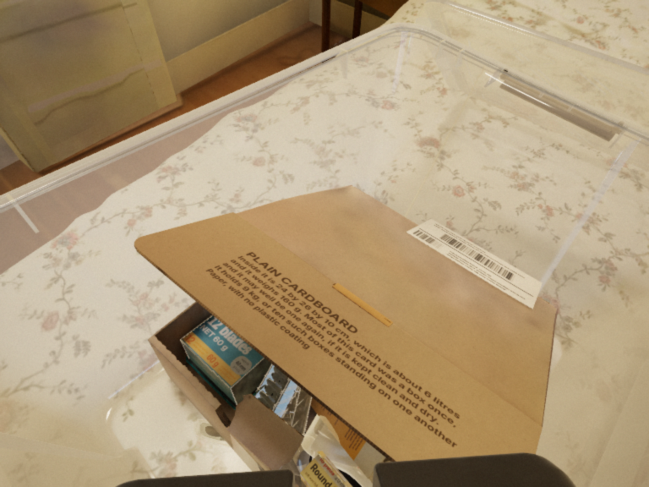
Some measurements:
The brown cardboard box seen at column 393, row 363 has a depth from the camera of 0.254 m.
Seen from the camera, the spot at column 44, row 73 lies at a depth of 1.532 m.
The distance between the lens and the spot at column 395, row 354 is 0.262 m.
